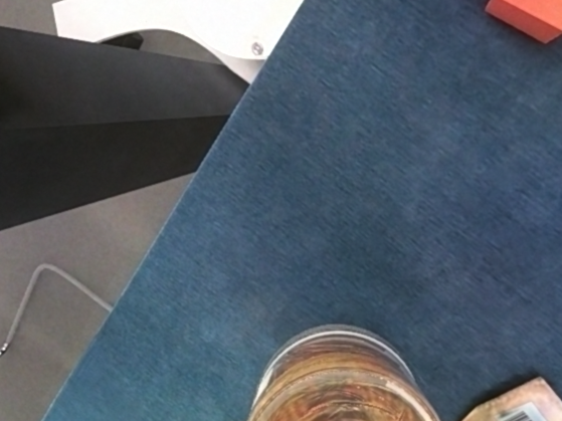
Guess how far the surface at (512,361) is from the lens. Give it in inches. Format: JSON
Answer:
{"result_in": 9.8}
Guess how far the surface at (423,94) is from the lens. Give it in inches. Format: JSON
Answer:
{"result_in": 9.1}
Guess how far the surface at (218,195) is from the lens. Give it in inches. Format: JSON
Answer:
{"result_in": 11.4}
Guess how far the surface at (212,237) is from the lens. Give it in inches. Format: JSON
Answer:
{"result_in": 11.8}
Guess how far the surface at (455,324) is from the lens. Give it in inches. Format: JSON
Answer:
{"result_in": 10.0}
Guess how far the surface at (146,328) is from the lens. Give it in inches. Format: JSON
Answer:
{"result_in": 13.5}
Please give distance of the surface at (252,213) from the surface at (512,361). Give it in inches. Format: JSON
Answer:
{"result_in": 7.6}
Now find how far the surface at (455,324) is from the surface at (218,195). Give it in inches. Format: JSON
Answer:
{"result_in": 7.0}
